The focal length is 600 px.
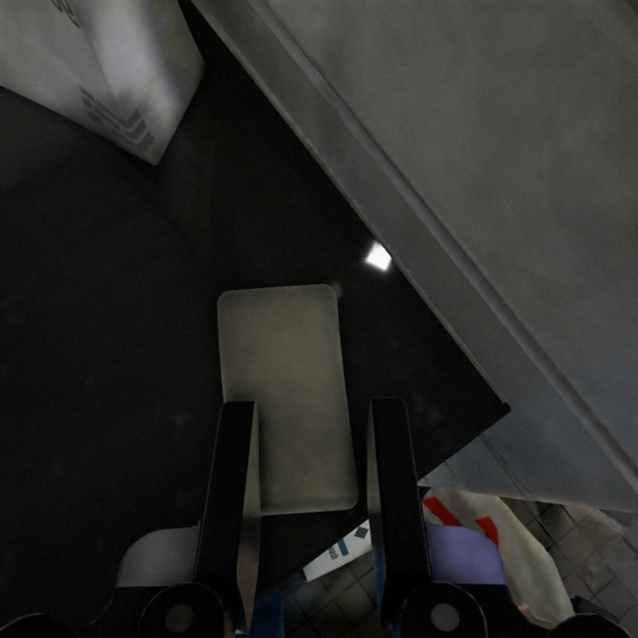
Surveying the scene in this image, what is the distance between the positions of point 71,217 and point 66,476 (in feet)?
0.24

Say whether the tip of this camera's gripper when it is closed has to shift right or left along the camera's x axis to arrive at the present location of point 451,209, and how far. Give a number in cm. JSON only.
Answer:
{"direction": "right", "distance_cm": 2.9}

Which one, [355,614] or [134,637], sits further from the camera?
[355,614]

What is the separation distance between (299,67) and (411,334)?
0.252ft

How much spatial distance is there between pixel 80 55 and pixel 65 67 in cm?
2.0

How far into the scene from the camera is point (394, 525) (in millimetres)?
98

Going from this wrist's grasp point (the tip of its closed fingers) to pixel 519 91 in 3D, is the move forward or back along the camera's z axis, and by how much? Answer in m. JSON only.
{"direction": "back", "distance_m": 0.039}

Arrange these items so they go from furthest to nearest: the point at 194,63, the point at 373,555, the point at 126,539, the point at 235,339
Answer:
1. the point at 194,63
2. the point at 126,539
3. the point at 235,339
4. the point at 373,555

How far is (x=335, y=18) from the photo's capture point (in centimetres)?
12.3

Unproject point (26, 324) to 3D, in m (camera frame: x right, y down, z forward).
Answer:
(-0.081, 0.001, 0.166)

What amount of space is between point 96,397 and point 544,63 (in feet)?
0.44

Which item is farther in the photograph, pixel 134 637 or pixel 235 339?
pixel 235 339

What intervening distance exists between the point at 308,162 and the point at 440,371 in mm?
73

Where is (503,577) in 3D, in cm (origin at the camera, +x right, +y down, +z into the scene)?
(2.9, 4.1, 9.4)

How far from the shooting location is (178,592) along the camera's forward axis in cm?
8.7

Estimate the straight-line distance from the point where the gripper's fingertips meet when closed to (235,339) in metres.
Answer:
0.03

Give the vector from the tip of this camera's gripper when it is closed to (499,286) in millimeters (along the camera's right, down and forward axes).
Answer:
(40, -31, 2)

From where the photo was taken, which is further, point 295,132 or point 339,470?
point 295,132

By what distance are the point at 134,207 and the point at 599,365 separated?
0.13m

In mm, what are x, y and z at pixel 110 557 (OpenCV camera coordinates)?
(-53, 61, 152)

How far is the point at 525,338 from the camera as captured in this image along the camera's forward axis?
0.14m

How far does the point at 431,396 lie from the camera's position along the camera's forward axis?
165 mm

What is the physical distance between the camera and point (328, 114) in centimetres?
15.5

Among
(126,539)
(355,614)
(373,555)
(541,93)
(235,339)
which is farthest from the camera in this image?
(355,614)

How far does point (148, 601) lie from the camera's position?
91 mm

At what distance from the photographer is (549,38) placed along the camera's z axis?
78 millimetres

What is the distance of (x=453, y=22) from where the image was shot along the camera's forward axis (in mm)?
92
